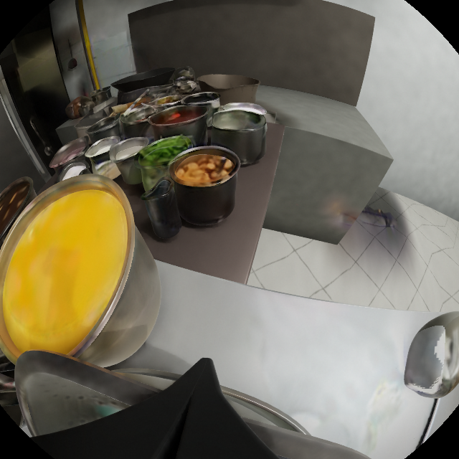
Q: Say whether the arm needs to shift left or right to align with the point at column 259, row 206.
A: right
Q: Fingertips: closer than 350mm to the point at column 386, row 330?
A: yes
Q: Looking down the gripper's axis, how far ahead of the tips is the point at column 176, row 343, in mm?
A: about 111mm
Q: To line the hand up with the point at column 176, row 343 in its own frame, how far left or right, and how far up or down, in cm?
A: left by 4.8cm, down by 6.8cm
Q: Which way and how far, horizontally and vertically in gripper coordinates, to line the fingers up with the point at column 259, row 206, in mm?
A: right by 79mm, up by 96mm
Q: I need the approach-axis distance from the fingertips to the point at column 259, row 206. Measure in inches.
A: about 15.0in
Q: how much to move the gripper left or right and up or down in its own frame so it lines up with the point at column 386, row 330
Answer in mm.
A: right by 215mm, down by 76mm
